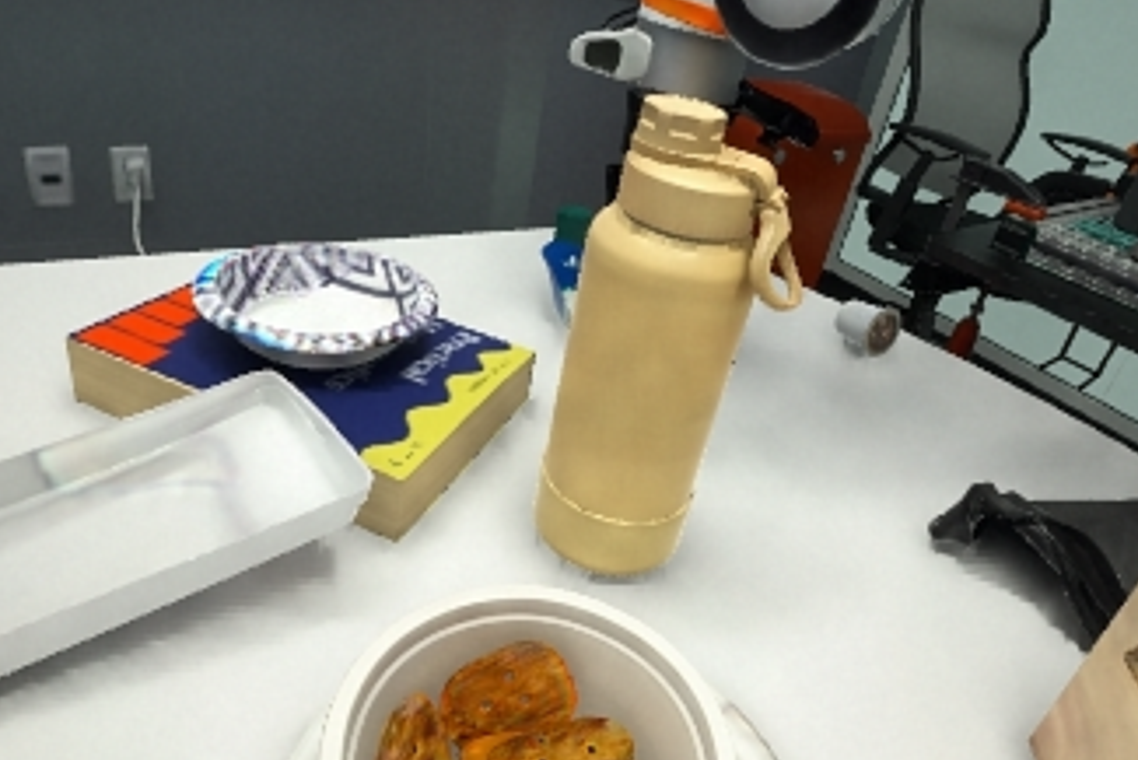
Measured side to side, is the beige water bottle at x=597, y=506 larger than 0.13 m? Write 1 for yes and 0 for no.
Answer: 0
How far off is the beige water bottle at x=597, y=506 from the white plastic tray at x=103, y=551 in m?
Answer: I'd say 0.243 m.
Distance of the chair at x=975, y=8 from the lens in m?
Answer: 2.086 m, roughly.
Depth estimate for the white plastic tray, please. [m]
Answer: 0.383 m.
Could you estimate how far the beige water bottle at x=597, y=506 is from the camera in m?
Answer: The beige water bottle at x=597, y=506 sits about 0.440 m away.
